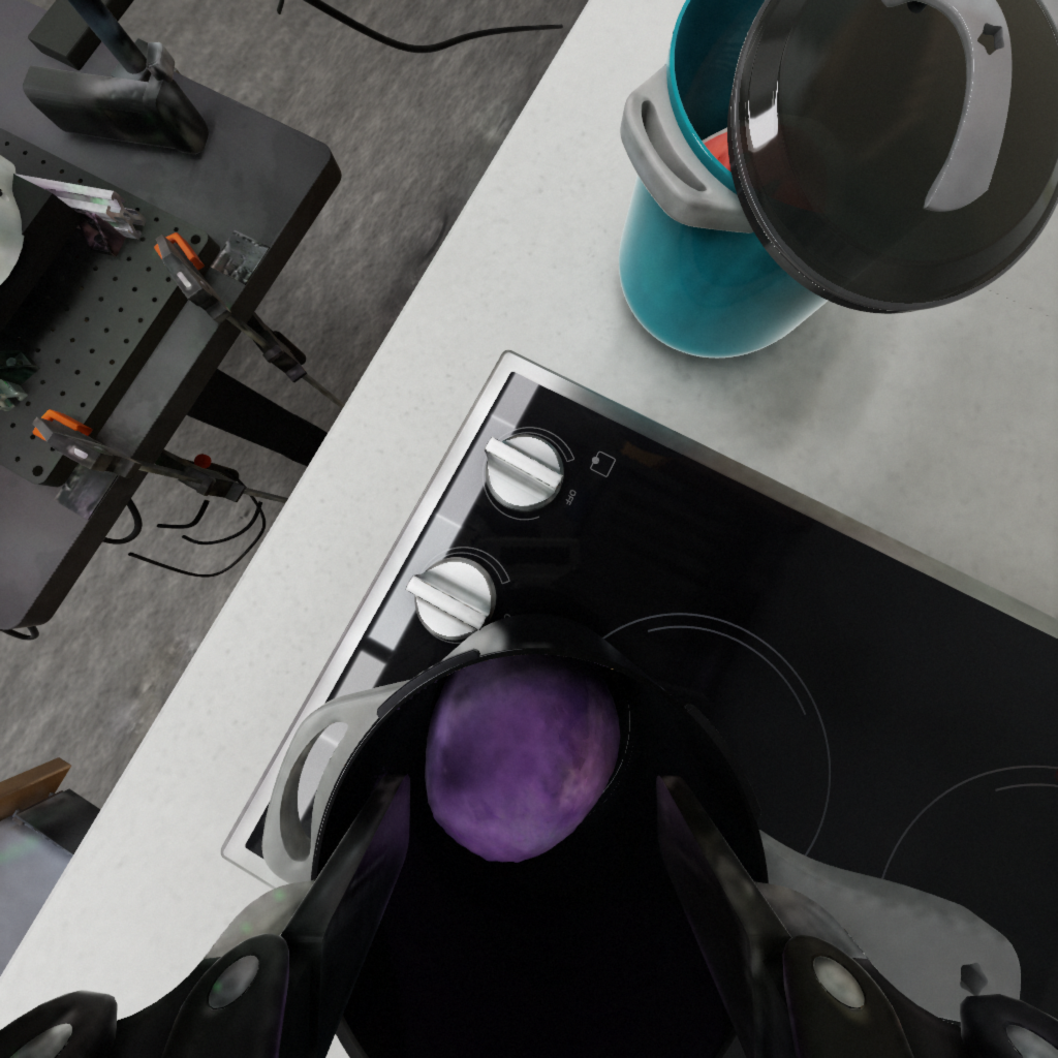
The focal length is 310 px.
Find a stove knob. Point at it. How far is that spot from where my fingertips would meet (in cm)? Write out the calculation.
Where the fingertips would meet: pixel (531, 786), depth ≈ 9.3 cm
Stove knob: pixel (529, 472), depth ≈ 14.6 cm
Forward = object depth - fingertip depth = 14.6 - 9.3 = 5.3 cm
Right of the fingertips ≈ -0.1 cm
Down from the fingertips ≈ -10.6 cm
Total distance = √(forward² + right² + down²) = √(5.3² + (-0.1)² + (-10.6)²) = 11.9 cm
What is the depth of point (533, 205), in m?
0.188
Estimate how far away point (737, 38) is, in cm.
12.6
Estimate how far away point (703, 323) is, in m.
0.145
